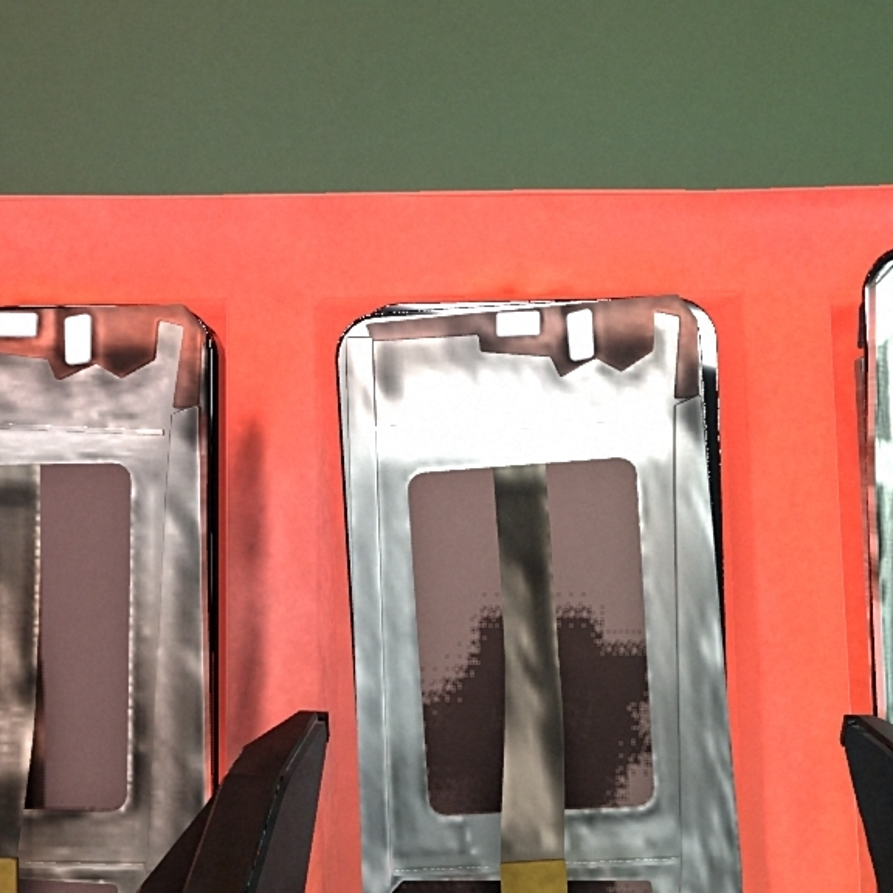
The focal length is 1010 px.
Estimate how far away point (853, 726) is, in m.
0.16
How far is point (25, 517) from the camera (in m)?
0.20
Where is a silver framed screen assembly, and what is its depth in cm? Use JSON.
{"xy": [535, 696], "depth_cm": 19.7}
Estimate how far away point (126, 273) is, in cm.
20.1
